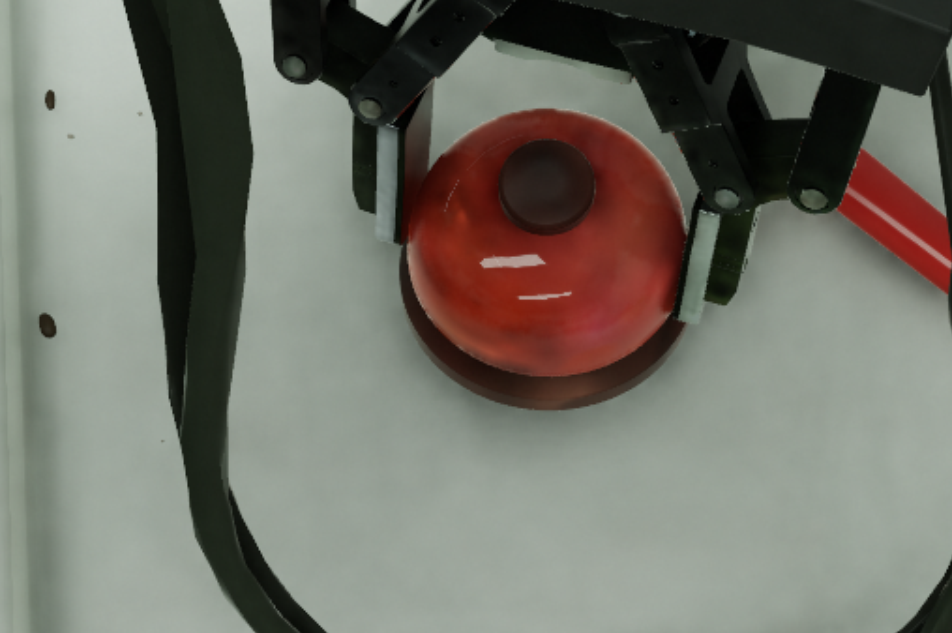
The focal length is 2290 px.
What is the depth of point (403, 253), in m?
0.550
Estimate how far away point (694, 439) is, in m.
0.555
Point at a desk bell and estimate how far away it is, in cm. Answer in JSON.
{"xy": [499, 220], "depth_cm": 51.9}
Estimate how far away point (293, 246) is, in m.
0.582
